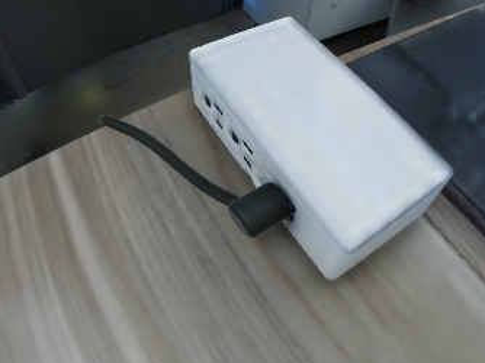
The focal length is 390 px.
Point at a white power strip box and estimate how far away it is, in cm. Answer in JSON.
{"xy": [311, 119], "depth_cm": 18.7}
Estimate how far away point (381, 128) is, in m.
0.19
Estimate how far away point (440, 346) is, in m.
0.17
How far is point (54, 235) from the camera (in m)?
0.18
